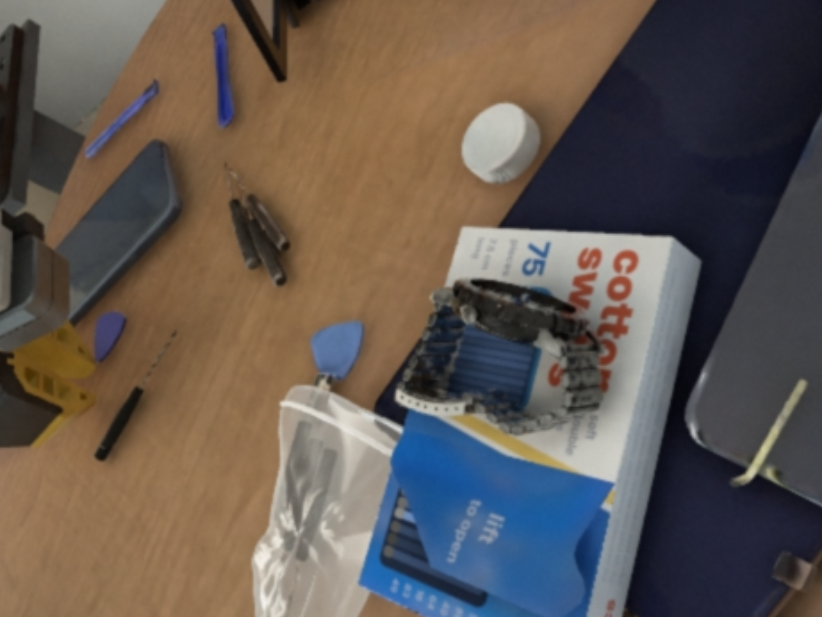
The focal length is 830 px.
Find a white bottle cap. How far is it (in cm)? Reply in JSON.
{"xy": [493, 143], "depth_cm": 32.9}
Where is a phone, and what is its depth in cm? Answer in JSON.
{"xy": [97, 241], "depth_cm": 52.8}
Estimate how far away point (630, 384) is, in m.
0.243
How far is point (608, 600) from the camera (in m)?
0.238
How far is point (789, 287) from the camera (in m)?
0.232
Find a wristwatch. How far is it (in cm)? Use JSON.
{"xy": [548, 323], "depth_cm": 23.4}
